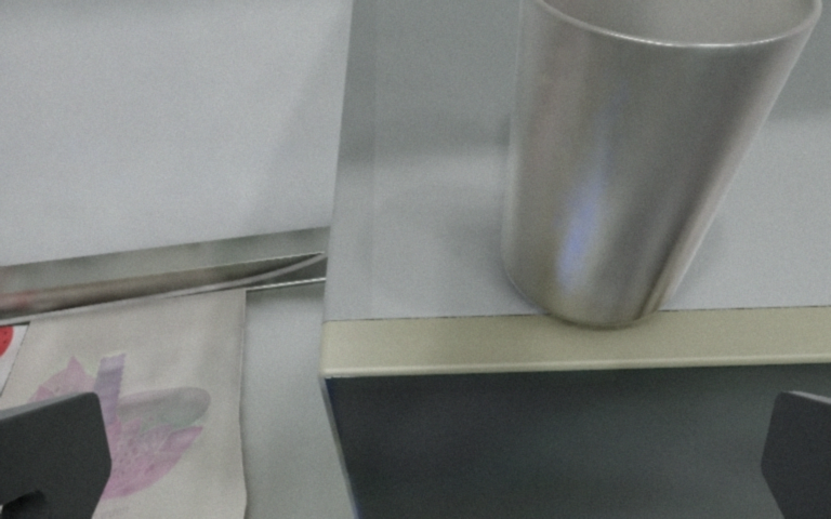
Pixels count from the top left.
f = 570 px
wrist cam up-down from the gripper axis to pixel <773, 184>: up 0.2 inches
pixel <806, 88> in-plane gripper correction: right 7.8 inches, up 1.7 inches
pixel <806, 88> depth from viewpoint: 11.6 inches
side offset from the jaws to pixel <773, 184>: right 5.8 inches
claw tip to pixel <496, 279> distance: 4.9 inches
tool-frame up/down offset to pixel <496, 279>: down 0.8 inches
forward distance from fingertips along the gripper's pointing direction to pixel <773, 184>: 6.5 inches
